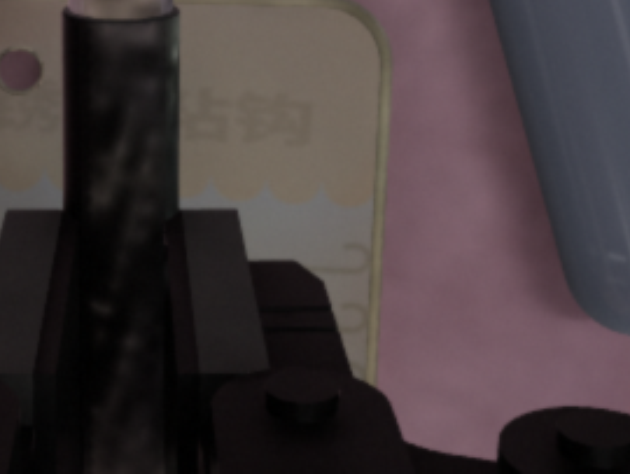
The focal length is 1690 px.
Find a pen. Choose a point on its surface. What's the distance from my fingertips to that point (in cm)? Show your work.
Where the fingertips would meet: pixel (122, 340), depth ≈ 15.0 cm
Pen: pixel (127, 283), depth ≈ 14.8 cm
Ahead = object depth − fingertip depth = 14.8 − 15.0 = -0.2 cm
Right of the fingertips ≈ 0.0 cm
Down from the fingertips ≈ -0.5 cm
Total distance = √(ahead² + right² + down²) = √((-0.2)² + 0.0² + (-0.5)²) = 0.5 cm
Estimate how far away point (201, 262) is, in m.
0.14
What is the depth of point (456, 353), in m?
0.24
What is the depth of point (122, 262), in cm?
14.8
